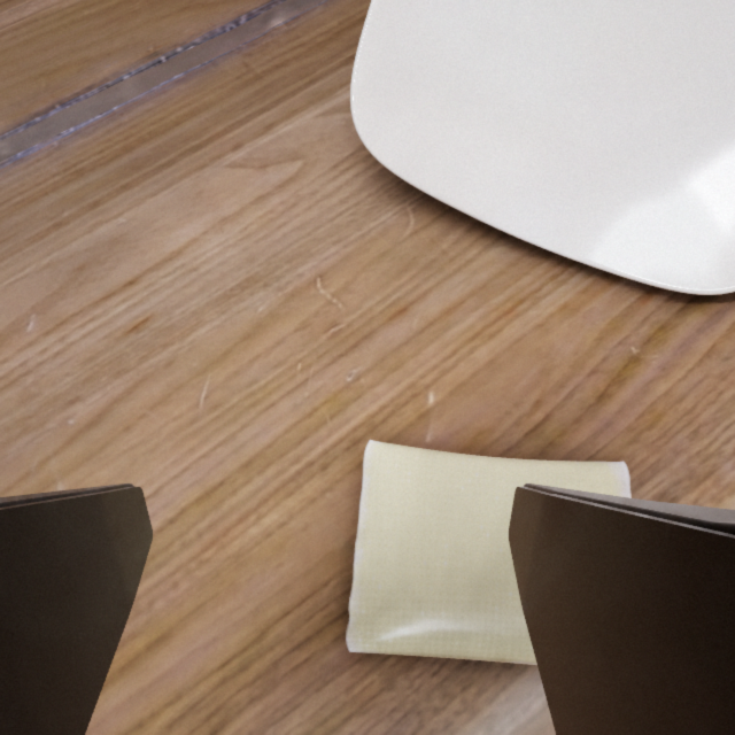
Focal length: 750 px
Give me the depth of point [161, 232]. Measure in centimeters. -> 36.1
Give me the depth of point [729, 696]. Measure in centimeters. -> 5.2
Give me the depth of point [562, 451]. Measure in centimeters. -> 30.8
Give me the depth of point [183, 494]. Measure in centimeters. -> 30.0
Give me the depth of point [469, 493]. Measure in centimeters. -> 28.4
